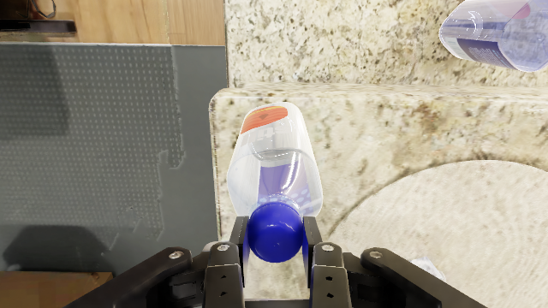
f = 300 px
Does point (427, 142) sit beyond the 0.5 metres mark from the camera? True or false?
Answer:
False.
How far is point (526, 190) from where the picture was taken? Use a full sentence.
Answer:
From where the picture was taken, point (526, 190) is about 0.355 metres away.
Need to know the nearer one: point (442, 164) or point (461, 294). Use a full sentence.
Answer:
For point (442, 164) versus point (461, 294), closer to the camera is point (461, 294).
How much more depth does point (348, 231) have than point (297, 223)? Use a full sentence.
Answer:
Along the optical axis, point (348, 231) lies beyond point (297, 223) by 0.222 metres.
